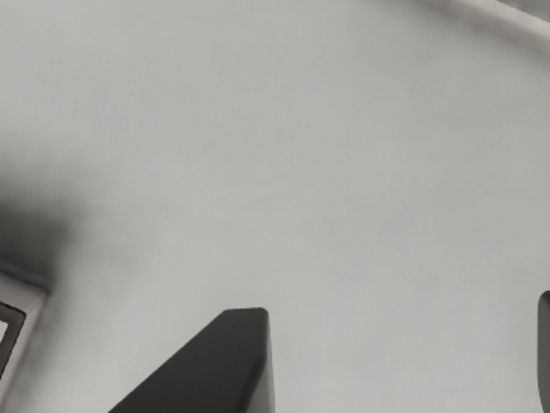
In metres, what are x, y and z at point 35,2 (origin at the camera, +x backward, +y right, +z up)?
(-0.138, -0.028, 0.023)

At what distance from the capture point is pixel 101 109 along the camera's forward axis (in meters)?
0.140

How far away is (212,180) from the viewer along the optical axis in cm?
14.0

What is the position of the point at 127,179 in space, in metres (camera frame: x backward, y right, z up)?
(-0.140, -0.017, 0.003)

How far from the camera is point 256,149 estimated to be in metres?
0.140

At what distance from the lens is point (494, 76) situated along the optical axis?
0.139 meters

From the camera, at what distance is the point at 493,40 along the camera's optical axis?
138mm

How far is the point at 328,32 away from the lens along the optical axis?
0.138 meters

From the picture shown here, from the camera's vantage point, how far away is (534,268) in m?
0.141

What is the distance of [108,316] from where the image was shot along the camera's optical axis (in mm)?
142

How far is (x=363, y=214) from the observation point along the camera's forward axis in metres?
0.141
